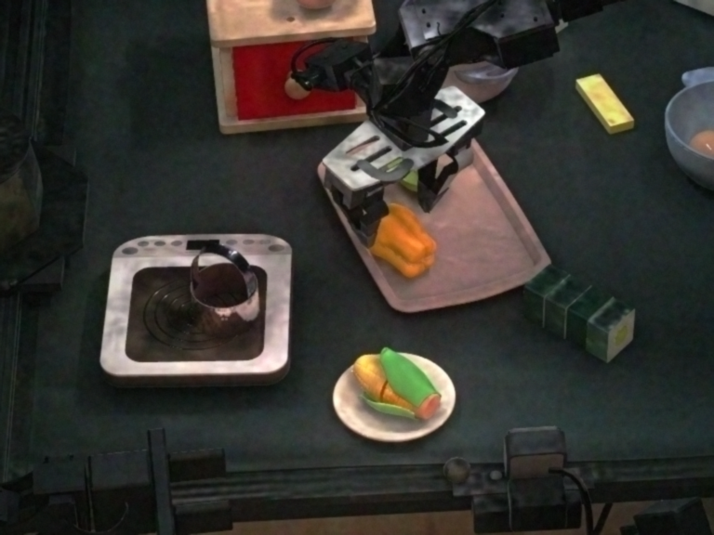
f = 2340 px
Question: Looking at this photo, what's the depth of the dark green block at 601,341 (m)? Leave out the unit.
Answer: 1.92

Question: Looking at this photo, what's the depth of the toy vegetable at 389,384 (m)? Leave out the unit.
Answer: 1.87

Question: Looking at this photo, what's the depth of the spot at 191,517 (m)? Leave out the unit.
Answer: 1.52

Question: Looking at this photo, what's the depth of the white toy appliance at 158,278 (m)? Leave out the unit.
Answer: 1.98

